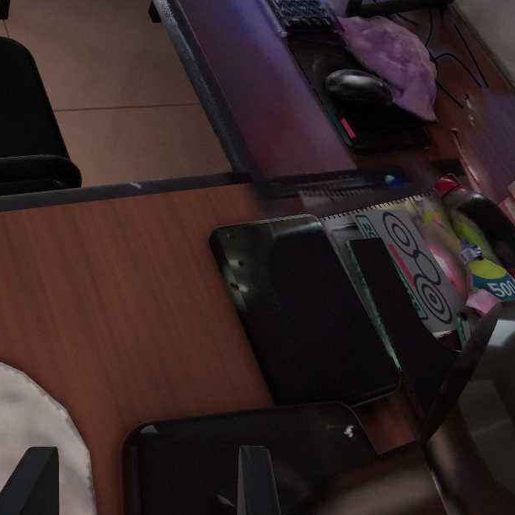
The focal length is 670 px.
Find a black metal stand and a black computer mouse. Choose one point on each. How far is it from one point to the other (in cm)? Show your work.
Black metal stand: at (362, 12), depth ≈ 120.7 cm
Black computer mouse: at (343, 91), depth ≈ 104.6 cm
Offset across the image ≈ 18.8 cm
Depth offset = 120.7 − 104.6 = 16.1 cm
Distance = √(offset across the image² + depth offset²) = √(18.8² + 16.1²) = 24.8 cm
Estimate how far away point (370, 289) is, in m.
0.835
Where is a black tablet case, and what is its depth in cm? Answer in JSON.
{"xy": [342, 354], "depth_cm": 77.1}
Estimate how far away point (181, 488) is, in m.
0.600
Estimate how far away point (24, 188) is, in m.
1.249
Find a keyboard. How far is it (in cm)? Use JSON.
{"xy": [292, 15], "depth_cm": 112.1}
